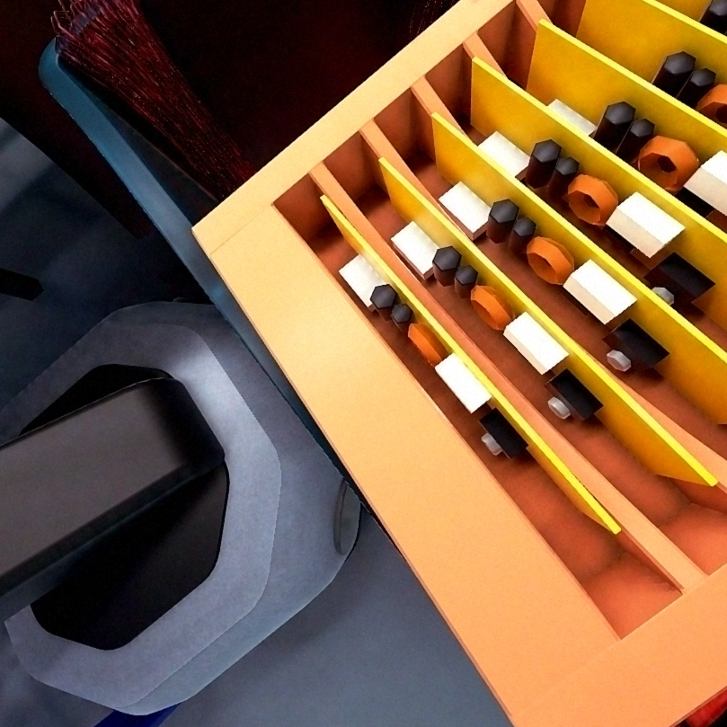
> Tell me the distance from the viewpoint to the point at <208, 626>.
About 46.9 centimeters
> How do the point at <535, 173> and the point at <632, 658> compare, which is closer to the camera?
The point at <632, 658>
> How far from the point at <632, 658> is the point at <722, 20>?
About 14.7 centimeters
